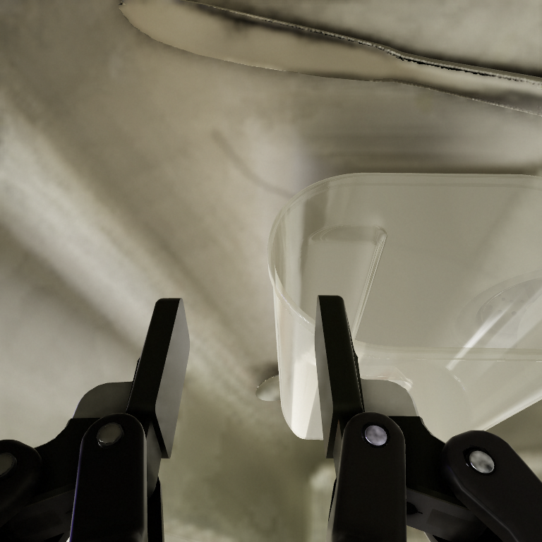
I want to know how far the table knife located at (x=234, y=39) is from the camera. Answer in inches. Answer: ~6.4 in
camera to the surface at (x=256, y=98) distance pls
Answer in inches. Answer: ~7.4 in
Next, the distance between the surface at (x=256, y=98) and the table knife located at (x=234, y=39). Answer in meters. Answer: ~0.028 m
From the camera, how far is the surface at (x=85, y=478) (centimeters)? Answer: ~7.7 cm
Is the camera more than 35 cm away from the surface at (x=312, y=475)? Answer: yes
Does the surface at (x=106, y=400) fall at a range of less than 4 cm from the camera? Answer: no
